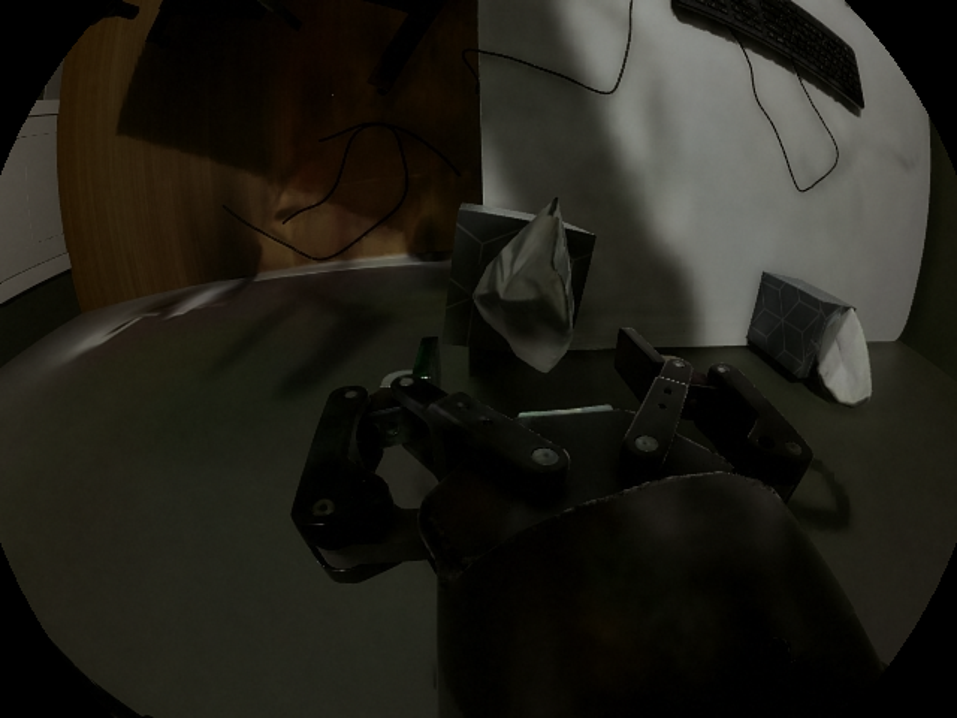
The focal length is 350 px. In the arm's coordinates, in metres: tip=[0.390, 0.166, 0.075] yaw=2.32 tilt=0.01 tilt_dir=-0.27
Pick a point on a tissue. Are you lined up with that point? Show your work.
Tissue: pixel (518, 286)
Going straight down, the gripper lands at: (511, 299)
Gap right in the picture ≈ 0.004 m
Gap up in the picture ≈ 0.010 m
Picture right, in the arm's axes = (cos(yaw), sin(yaw)) = (cos(2.32), sin(2.32)) = (-0.681, 0.732)
Picture up, in the arm's axes = (-sin(yaw), cos(yaw)) = (-0.732, -0.681)
Move = gap right × picture right + gap up × picture up = 0.004 × (-0.681, 0.732) + 0.010 × (-0.732, -0.681) = (-0.010, -0.004) m
Goal = tip + move = (0.390, 0.166) + (-0.010, -0.004) = (0.380, 0.162) m
Length of the move = √((-0.010)² + (-0.004)²) = 0.011 m
Lined up (within 0.02 m)? 0.011 < 0.02, so yes
